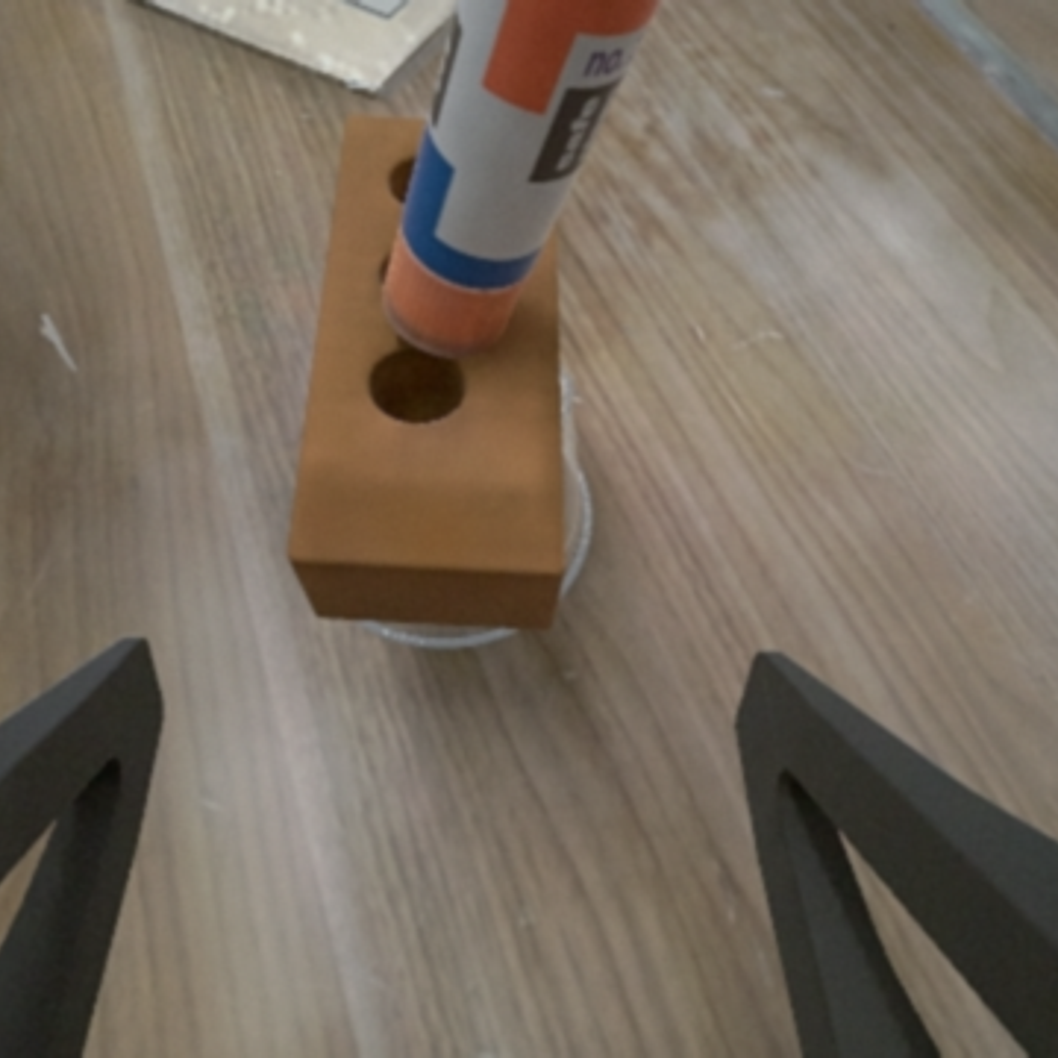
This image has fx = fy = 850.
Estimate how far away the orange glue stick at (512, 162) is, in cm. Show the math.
Actual size ≈ 2.5 cm
Edge pixels: (426, 121), (569, 189)
Size in pixels = √((569 - 426)² + (189 - 121)²) = 158 px
Distance = focal length · actual size / size in pixels = 850 · 2.5 / 158 = 13.4 cm
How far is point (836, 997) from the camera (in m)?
0.089
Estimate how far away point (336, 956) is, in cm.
20.1
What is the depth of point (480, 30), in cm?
11.4
